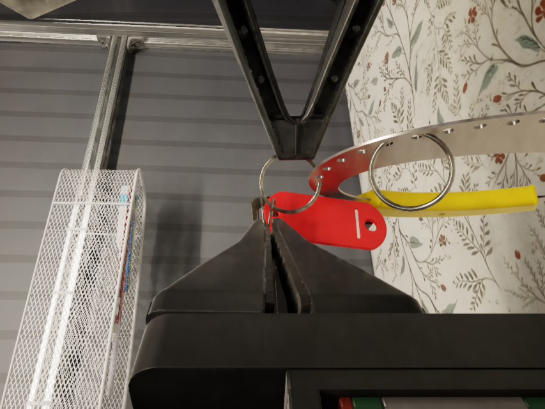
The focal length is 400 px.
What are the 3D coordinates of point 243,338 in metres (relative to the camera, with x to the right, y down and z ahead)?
(-0.004, 0.020, 0.060)

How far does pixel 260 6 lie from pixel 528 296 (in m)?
0.701

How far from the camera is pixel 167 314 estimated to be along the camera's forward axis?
0.064 meters

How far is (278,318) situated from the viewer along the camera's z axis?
64 millimetres

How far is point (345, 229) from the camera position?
156mm

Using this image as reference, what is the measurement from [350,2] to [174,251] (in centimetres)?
55.4

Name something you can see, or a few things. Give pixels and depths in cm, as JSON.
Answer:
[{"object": "white mesh basket", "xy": [129, 358], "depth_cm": 52.1}]

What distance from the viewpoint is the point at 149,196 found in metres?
0.672

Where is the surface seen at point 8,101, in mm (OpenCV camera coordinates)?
(-497, -194, 725)

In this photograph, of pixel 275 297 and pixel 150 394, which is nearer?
pixel 150 394

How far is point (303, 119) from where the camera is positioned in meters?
0.139

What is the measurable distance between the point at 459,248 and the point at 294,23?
24.56 inches

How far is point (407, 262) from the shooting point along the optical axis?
498mm

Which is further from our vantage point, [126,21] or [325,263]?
[126,21]

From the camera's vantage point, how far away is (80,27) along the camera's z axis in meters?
0.772

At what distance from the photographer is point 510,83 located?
1.059 feet

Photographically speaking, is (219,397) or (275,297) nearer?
(219,397)

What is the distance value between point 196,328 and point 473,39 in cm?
40.2
